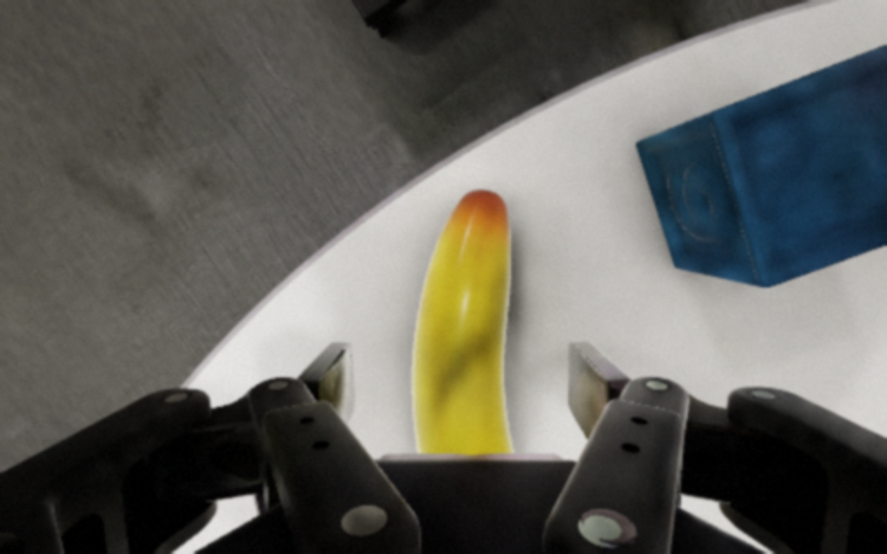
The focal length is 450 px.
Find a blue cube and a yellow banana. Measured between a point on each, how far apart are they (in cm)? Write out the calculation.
Blue cube: pixel (770, 222), depth ≈ 13.3 cm
Yellow banana: pixel (468, 246), depth ≈ 15.6 cm
Difference across the image ≈ 8.7 cm
Depth difference = 15.6 - 13.3 = 2.3 cm
Total distance = sqrt(difference across the image^2 + depth difference^2) = sqrt(8.7^2 + 2.3^2) = 9.0 cm
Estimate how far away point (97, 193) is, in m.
0.912
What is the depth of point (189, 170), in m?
0.905
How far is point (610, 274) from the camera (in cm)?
18.6
